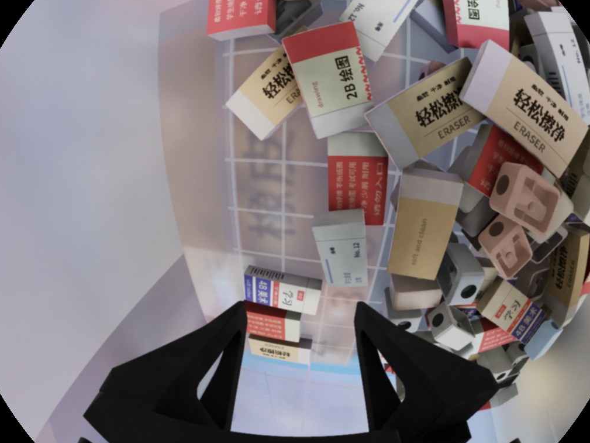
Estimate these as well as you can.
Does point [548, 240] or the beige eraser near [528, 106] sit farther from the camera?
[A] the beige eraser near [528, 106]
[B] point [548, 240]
B
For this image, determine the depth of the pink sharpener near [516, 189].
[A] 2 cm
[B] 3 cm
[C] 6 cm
C
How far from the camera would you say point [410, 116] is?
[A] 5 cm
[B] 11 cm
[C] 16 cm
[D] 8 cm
D
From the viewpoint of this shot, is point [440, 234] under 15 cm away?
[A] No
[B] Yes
B
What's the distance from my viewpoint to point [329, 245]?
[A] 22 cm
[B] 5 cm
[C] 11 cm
C
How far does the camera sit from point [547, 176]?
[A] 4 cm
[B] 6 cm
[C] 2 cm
B
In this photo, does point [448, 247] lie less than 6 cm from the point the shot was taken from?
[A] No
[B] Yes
A
